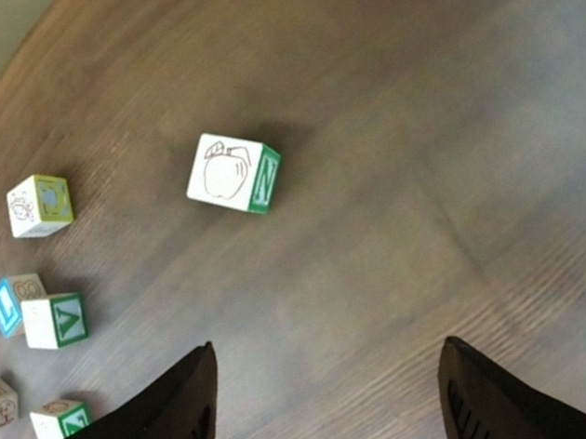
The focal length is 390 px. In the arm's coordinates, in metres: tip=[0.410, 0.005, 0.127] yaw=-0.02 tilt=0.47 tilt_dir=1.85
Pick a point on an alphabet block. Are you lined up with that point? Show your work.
Alphabet block: at (225, 162)
Where the gripper would land: (352, 301)
Gap right in the image ≈ -0.050 m
Gap up in the image ≈ 0.065 m
Image right, in the arm's axes = (cos(yaw), sin(yaw)) = (cos(-0.02), sin(-0.02)) = (1.000, -0.020)
Image up, in the arm's axes = (-sin(yaw), cos(yaw)) = (0.020, 1.000)
Move = gap right · image right + gap up · image up = -0.050 · (1.000, -0.020) + 0.065 · (0.020, 1.000) = (-0.049, 0.066) m
Goal = tip + move = (0.410, 0.005) + (-0.049, 0.066) = (0.361, 0.071) m
Distance to move = √((-0.049)² + 0.066²) = 0.082 m
Lined up (within 0.02 m)? 0.082 ≥ 0.02, so no
